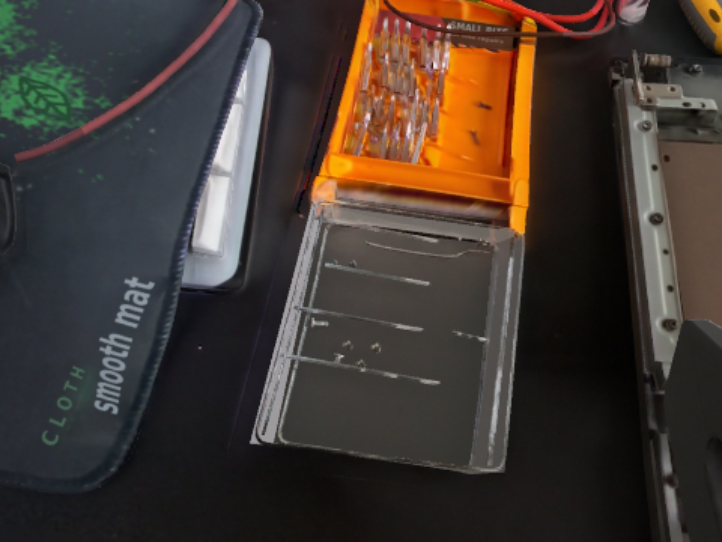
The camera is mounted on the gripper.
Operator: What distance is there between pixel (677, 160) and the orange screw bit box seen at (442, 124)? A rough figure will do.
Robot: 11 centimeters
Operator: Let me know the depth of the orange screw bit box seen at (442, 124). A rough figure will do.
Robot: 42 centimeters
Operator: I want to know how far pixel (5, 316) is from pixel (59, 161). A rough figure will do.
Robot: 7 centimeters
Operator: Could you estimate how far pixel (200, 166) is from the camera? A rough figure will do.
Robot: 38 centimeters
Operator: camera to pixel (5, 316) distance pls
A rough figure will do.
Robot: 36 centimeters
